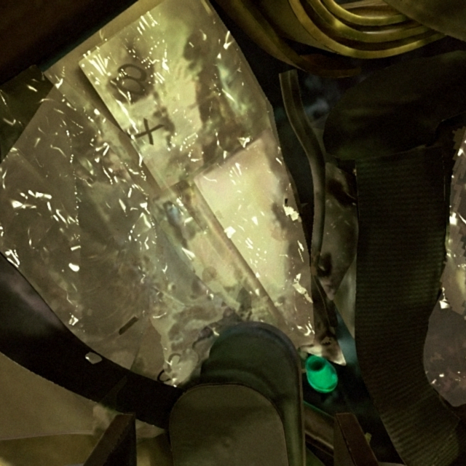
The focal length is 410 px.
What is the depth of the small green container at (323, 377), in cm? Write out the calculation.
True size ≈ 2.1 cm
Endpoints: (306, 360), (334, 387)
Size in the image = √((334 − 306)² + (387 − 360)²) = 39 px
Distance from the camera = focal length × true size / size in the image = 410 × 2.1 / 39 = 22.1 cm
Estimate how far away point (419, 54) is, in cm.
19.4
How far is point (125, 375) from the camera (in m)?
0.165
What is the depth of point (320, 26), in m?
0.135
